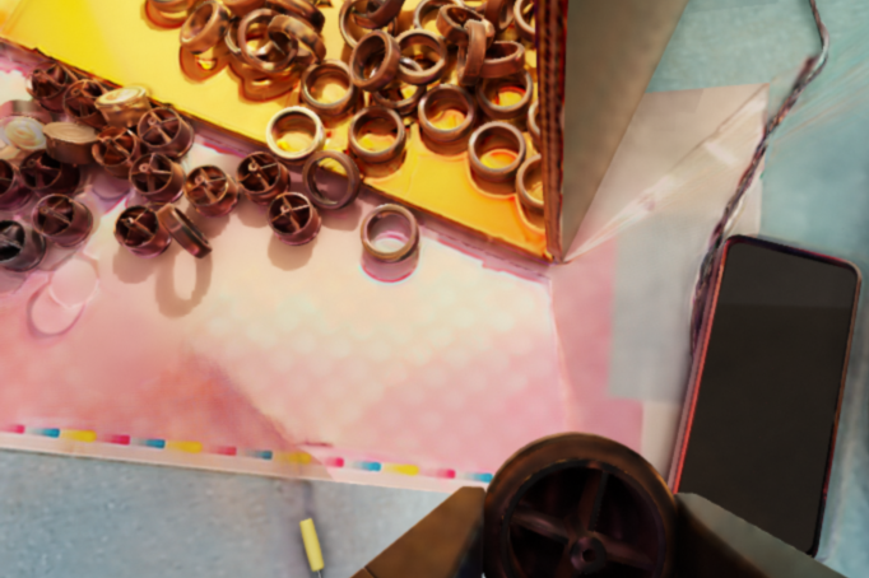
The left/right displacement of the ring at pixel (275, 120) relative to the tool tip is 143 mm to the left.
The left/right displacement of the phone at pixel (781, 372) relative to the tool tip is 132 mm to the right.
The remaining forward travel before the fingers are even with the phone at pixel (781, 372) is 218 mm.
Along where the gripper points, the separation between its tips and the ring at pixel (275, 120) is 279 mm.
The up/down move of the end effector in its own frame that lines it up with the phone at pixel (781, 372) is 42 mm down.
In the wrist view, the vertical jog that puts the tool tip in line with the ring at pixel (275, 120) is 87 mm up.
